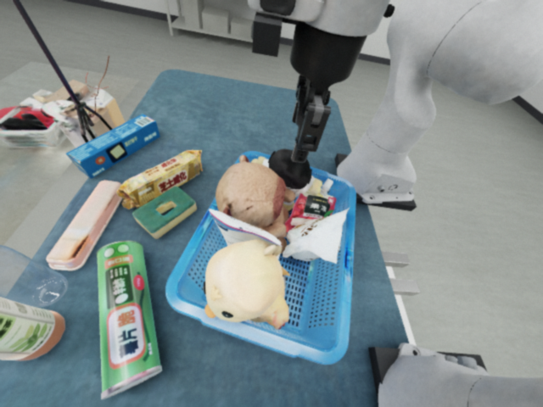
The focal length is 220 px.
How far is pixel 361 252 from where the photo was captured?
50.2 centimetres

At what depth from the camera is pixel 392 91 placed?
42.4 centimetres

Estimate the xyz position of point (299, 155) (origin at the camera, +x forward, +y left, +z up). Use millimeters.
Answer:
(307, -41, 68)

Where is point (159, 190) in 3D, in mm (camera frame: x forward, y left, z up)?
(485, 252, 30)

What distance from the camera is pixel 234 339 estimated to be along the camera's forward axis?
0.36m

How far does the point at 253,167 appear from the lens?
0.32m

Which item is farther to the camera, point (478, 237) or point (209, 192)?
point (478, 237)

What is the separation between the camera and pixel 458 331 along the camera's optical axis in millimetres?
1168

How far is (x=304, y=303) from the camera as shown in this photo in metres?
0.41

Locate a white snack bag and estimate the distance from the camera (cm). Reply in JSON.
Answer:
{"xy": [323, 231], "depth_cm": 38.3}

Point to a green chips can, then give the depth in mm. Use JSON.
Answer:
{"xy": [119, 315], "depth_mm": 303}

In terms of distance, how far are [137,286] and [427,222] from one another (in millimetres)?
1856

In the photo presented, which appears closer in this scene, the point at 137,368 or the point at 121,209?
the point at 137,368

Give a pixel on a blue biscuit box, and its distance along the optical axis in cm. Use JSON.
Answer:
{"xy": [137, 130], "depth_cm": 54.7}

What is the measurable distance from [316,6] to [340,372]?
0.49 meters

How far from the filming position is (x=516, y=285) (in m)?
1.40

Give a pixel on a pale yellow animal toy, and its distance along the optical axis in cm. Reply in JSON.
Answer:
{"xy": [243, 291], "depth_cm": 22.8}

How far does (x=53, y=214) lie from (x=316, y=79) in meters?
1.59

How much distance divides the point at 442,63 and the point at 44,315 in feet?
2.31

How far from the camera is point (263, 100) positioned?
0.82 m

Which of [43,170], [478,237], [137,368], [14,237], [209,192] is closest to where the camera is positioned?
[137,368]
